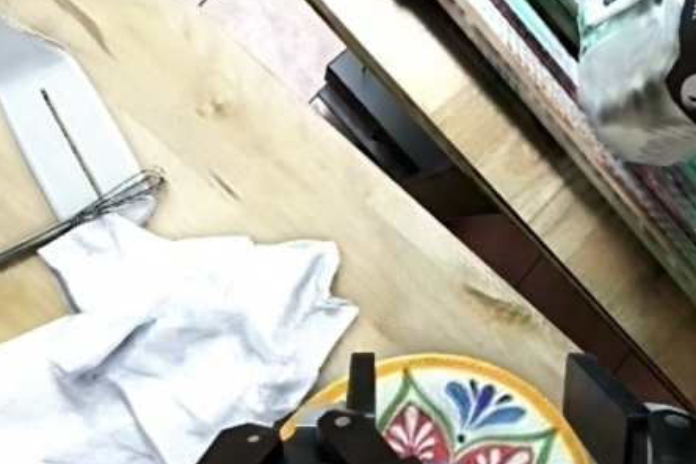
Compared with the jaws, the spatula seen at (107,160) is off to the left.
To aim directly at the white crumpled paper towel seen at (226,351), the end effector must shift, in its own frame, down.
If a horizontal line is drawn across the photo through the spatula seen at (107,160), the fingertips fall below it.
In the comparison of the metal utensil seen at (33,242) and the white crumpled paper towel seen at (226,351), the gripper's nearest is the white crumpled paper towel.
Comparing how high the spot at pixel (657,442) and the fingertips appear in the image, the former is lower.
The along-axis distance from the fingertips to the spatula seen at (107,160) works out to 0.22 m.
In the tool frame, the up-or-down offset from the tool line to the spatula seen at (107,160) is 0.06 m up.
